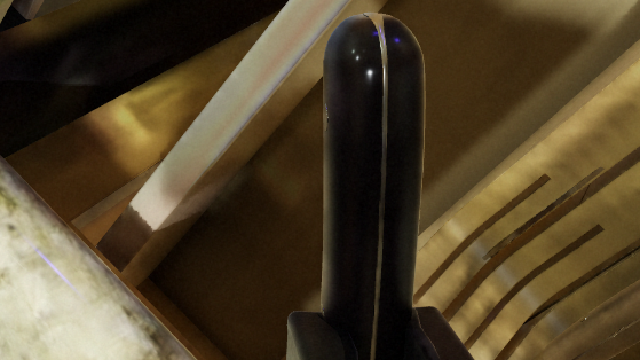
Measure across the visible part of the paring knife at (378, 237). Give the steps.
Real span ≈ 1.4 cm
Opposite edges: (322, 237), (417, 238)
Span in pixels = √((417 − 322)² + (238 − 237)²) = 95 px
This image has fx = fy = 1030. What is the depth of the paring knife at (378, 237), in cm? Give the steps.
Depth = focal length × real span / span in pixels = 1030 × 1.4 / 95 = 15.2 cm
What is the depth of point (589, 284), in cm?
33.4
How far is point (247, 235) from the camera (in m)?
0.432
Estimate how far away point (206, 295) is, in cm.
45.6
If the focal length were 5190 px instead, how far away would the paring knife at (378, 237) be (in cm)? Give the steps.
Depth = focal length × real span / span in pixels = 5190 × 1.4 / 95 = 76.5 cm
